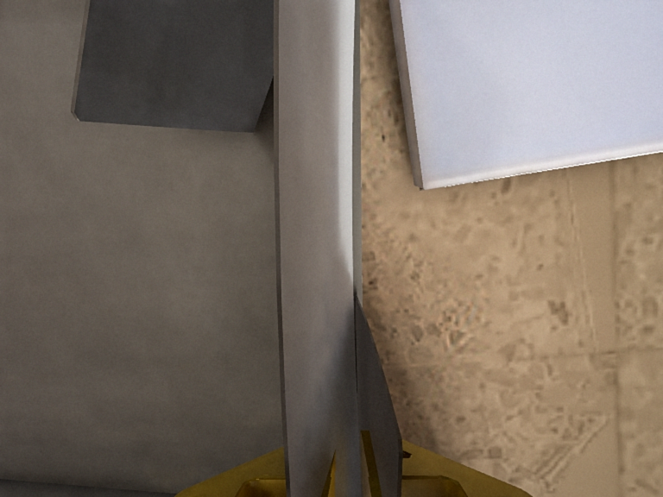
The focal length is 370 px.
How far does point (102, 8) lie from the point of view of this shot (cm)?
Approx. 4 cm.

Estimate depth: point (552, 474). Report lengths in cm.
Approx. 19 cm.

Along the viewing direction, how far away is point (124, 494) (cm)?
Approx. 14 cm.

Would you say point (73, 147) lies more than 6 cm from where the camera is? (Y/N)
Y.

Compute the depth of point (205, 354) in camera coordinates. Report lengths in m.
Approx. 0.12 m.

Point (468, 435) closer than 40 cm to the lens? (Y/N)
Y.

